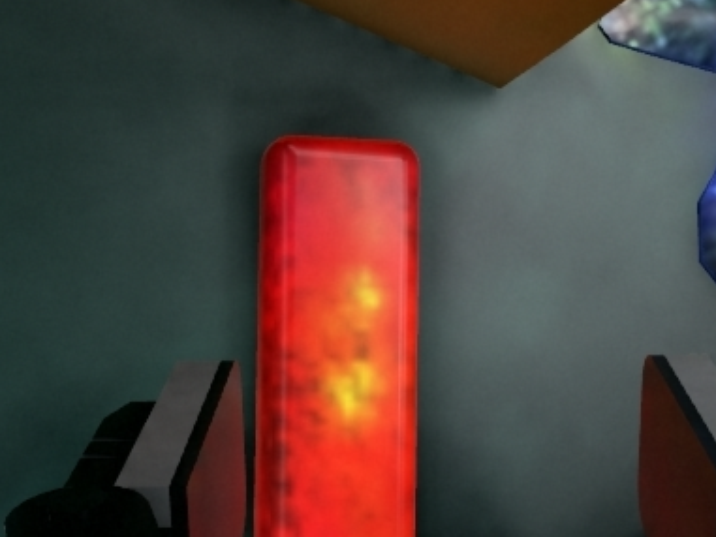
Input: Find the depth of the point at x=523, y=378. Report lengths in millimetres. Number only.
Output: 220
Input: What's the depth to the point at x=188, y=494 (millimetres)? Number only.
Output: 124
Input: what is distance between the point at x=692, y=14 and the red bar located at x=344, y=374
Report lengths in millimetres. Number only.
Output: 84
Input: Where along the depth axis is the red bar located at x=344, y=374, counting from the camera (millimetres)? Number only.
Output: 207
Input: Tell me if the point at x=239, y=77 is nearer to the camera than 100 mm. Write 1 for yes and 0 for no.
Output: 0
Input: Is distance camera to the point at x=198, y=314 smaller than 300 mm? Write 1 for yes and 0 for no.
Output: 1
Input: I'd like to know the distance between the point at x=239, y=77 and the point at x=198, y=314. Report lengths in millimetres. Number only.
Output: 38
